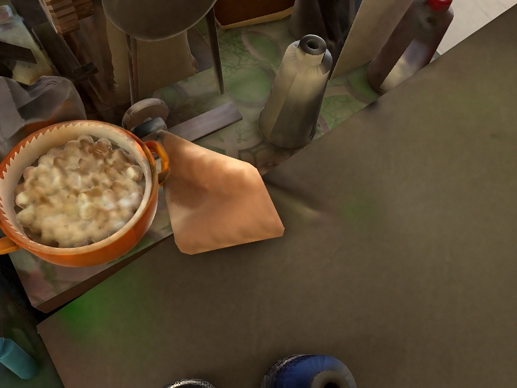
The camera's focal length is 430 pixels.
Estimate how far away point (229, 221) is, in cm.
35.1
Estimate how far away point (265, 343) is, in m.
0.354
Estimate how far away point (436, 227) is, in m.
0.364
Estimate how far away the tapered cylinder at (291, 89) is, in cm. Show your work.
Physical size ≈ 5.1 cm
Opposite edges: (273, 82), (321, 102)
Apparent size = √((321 - 273)² + (102 - 82)²) = 52 px
Depth = focal length × physical size / apparent size = 430 × 5.1 / 52 = 42.2 cm
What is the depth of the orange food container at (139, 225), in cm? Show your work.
Physical size ≈ 12.7 cm
Opposite edges: (84, 119), (84, 266)
Apparent size = 266 - 119 = 147 px
Depth = focal length × physical size / apparent size = 430 × 12.7 / 147 = 37.1 cm
